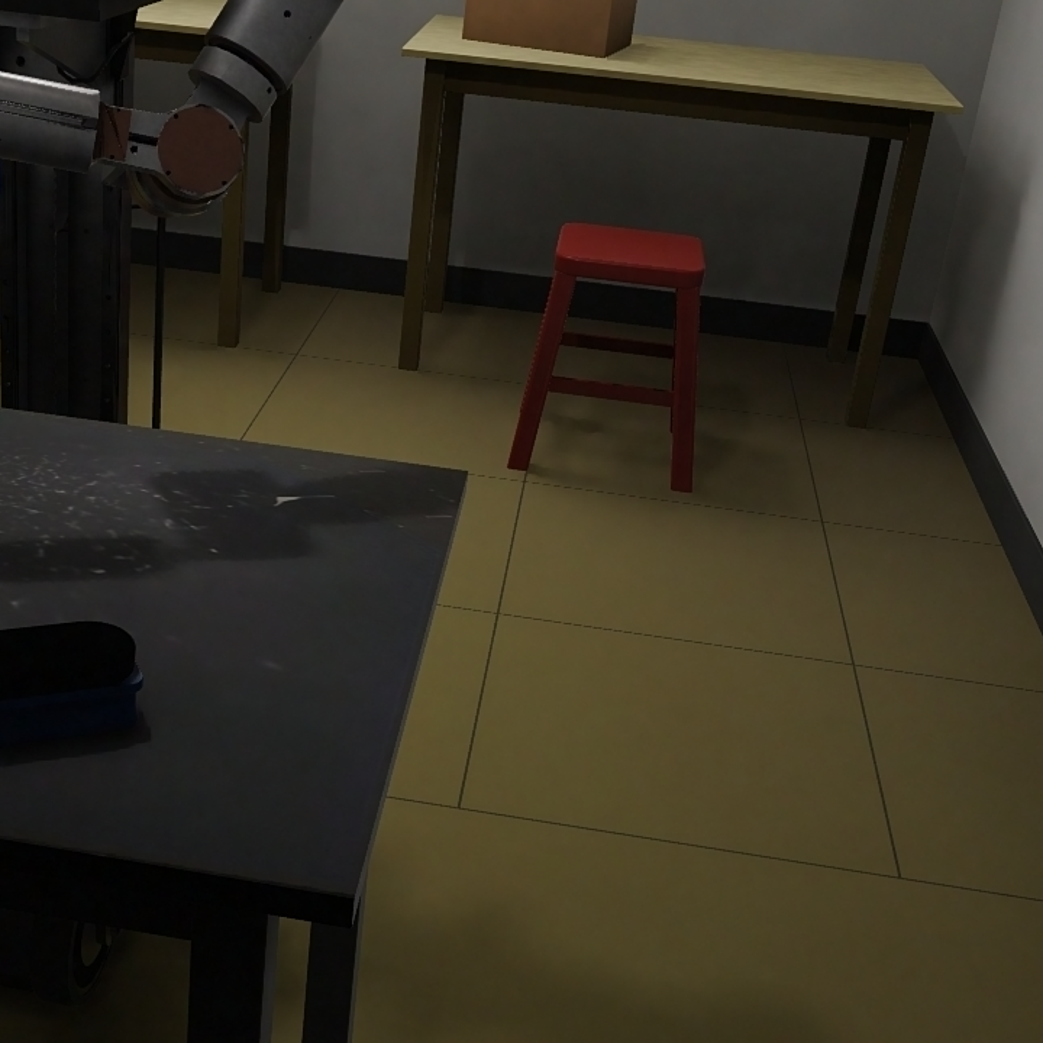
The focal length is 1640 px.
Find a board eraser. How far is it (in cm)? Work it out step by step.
Pixel: (97, 674)
Edge pixels: (31, 627), (45, 740)
Size in pixels = sqrt((45 - 31)^2 + (740 - 627)^2) = 114 px
True size ≈ 7.1 cm
Depth = focal length * true size / size in pixels = 1640 * 7.1 / 114 = 102.1 cm
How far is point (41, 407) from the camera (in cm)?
191.2
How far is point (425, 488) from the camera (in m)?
1.39
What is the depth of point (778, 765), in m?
2.44
